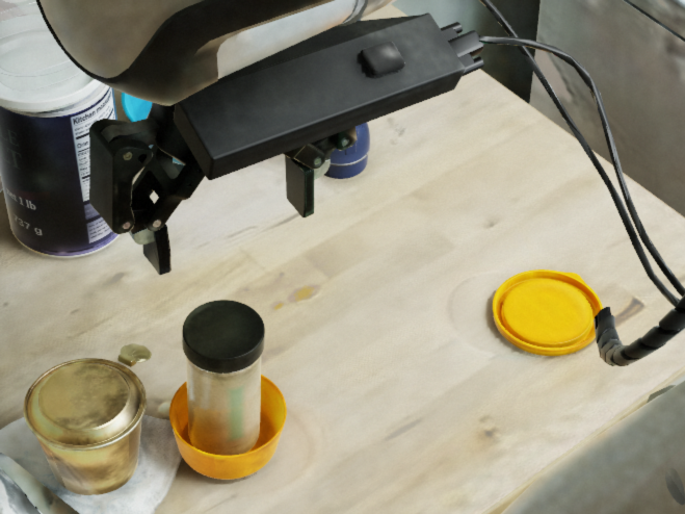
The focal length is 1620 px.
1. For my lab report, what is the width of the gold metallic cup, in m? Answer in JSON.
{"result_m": 0.070}
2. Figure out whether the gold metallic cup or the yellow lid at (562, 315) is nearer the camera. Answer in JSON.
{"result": "gold metallic cup"}
